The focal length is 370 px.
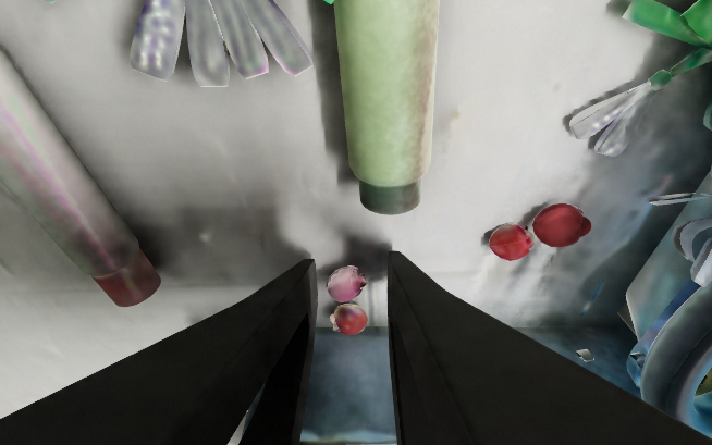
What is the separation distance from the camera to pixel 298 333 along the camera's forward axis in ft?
0.29

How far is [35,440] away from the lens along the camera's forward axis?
1.26 inches

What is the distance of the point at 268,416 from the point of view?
7.7cm

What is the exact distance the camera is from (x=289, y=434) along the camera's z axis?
75 mm

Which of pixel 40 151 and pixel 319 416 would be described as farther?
pixel 319 416

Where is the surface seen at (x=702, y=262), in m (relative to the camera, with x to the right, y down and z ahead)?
(0.064, 0.007, 0.066)

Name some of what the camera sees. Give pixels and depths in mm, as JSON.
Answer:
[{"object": "light green tube", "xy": [394, 72], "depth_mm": 57}, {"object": "small red ball", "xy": [345, 323], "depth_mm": 107}, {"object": "pinkish-grey tube", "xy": [5, 99], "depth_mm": 65}, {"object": "pink bead", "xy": [348, 276], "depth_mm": 97}, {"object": "clear plastic bow", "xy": [627, 121], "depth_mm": 72}]

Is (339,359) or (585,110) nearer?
(585,110)

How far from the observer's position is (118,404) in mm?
36

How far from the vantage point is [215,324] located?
0.180 ft

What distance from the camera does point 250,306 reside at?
0.204ft

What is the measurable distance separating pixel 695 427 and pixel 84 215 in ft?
0.42

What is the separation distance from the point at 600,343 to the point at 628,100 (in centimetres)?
7.6

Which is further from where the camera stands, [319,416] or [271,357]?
[319,416]

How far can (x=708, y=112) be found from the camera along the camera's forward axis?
0.224ft

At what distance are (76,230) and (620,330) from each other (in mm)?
149

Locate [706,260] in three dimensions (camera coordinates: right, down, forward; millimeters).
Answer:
(62, 7, 64)

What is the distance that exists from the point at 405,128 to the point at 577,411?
0.05m
